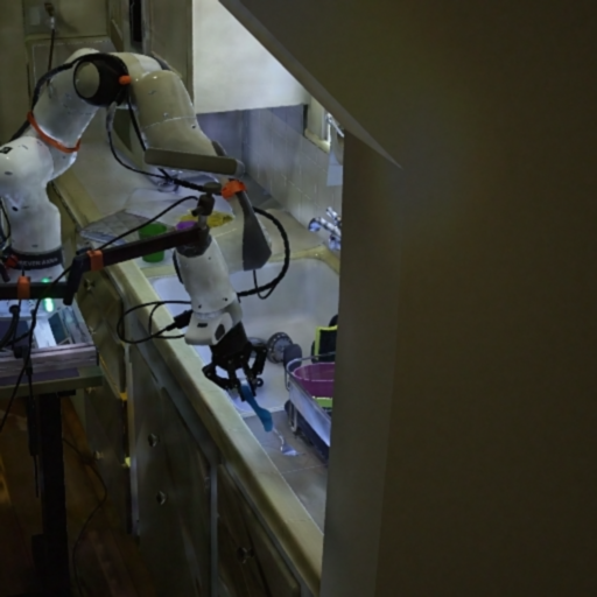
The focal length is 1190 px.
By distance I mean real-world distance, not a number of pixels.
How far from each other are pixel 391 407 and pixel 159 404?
191.4 cm

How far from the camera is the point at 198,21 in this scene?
295.7cm

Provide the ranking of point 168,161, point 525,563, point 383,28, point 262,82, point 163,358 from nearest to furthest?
point 383,28 < point 525,563 < point 168,161 < point 163,358 < point 262,82

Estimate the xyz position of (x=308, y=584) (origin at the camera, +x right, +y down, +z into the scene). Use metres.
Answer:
(0.016, 0.471, 1.954)

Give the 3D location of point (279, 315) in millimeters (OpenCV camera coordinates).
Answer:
(-51, 45, 3166)

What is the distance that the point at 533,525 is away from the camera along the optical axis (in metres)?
1.050

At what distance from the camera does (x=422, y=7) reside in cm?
80.4

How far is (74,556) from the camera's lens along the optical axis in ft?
11.147

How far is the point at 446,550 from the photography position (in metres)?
1.023

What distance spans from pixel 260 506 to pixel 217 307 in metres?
0.371

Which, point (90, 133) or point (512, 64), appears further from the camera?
point (90, 133)

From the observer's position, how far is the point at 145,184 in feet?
11.733

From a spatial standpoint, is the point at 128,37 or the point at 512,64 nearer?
the point at 512,64

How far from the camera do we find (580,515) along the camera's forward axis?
1068 mm

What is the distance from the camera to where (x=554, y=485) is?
1040mm

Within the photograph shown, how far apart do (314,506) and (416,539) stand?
3.634 ft

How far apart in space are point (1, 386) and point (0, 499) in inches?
52.85
